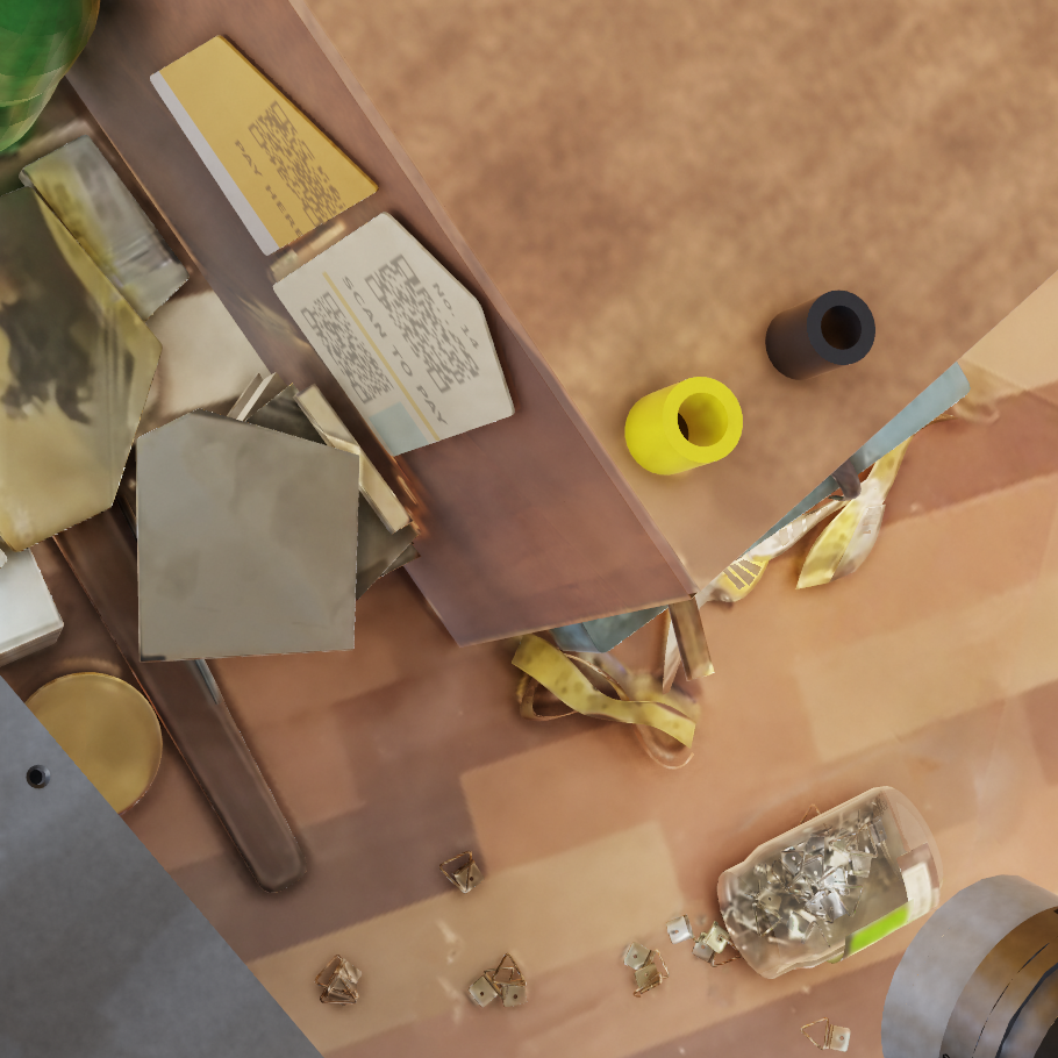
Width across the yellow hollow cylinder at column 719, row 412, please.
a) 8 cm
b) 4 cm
b
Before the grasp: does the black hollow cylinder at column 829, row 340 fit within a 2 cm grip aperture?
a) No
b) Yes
a
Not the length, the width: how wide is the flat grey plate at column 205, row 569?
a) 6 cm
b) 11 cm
b
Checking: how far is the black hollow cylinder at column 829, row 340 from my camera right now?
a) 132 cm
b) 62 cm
a
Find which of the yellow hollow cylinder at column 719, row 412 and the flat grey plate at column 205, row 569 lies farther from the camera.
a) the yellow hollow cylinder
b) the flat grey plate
b
